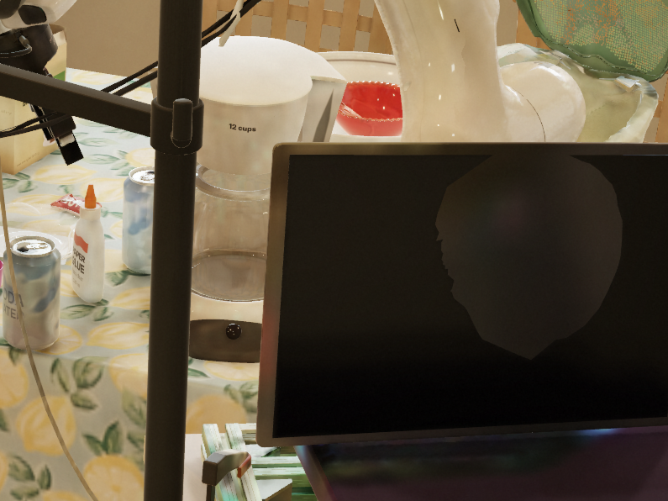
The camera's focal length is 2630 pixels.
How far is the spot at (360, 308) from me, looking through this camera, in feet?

about 7.2 feet

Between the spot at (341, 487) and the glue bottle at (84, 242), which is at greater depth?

the glue bottle at (84, 242)

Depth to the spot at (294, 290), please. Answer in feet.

about 7.1 feet

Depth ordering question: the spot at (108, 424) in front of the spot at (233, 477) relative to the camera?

no

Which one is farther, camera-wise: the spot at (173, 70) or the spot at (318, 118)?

the spot at (318, 118)

